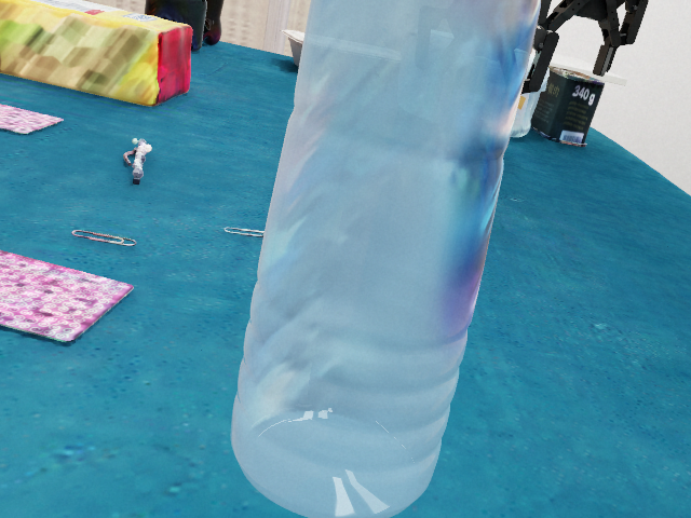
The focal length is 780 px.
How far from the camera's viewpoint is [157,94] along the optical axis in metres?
0.663

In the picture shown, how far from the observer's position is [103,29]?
25.37 inches

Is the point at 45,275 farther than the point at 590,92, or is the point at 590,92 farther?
the point at 590,92

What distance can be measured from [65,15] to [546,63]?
44.0cm

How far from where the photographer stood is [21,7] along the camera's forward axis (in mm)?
645

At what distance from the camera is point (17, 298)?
0.986ft

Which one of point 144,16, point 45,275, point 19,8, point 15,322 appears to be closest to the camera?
point 15,322

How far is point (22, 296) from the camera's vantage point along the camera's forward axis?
30.3cm

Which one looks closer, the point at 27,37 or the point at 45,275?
the point at 45,275

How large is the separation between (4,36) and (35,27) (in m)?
0.028

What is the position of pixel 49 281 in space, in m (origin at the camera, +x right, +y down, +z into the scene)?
(-0.121, 0.009, 0.319)

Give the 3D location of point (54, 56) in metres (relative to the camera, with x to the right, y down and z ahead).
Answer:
(-0.244, -0.170, 0.655)

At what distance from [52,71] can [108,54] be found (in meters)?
0.053

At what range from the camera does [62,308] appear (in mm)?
300

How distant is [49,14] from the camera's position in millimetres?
645

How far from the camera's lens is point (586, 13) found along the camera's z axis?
0.953 meters

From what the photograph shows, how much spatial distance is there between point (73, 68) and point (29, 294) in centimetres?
40.6

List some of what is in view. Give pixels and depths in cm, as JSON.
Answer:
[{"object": "clear water bottle", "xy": [392, 125], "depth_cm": 17.8}, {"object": "yellow food packet", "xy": [85, 35], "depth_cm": 64.8}]
